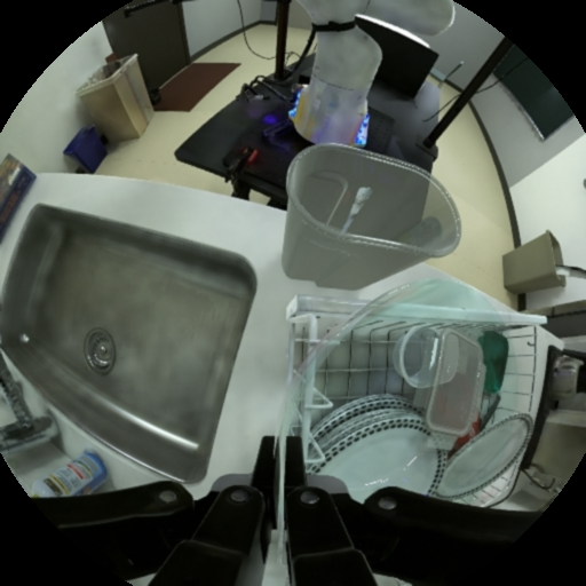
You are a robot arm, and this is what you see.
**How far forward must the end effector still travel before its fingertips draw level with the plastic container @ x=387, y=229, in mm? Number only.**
184

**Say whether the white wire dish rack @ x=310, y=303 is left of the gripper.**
No

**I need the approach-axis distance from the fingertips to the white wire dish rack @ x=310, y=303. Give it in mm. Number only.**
118

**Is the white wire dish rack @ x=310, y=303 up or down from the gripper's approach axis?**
up

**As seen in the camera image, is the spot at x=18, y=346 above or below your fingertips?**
Above

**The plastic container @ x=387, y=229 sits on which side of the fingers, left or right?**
right

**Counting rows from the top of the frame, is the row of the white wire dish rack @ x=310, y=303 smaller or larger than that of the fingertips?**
Smaller

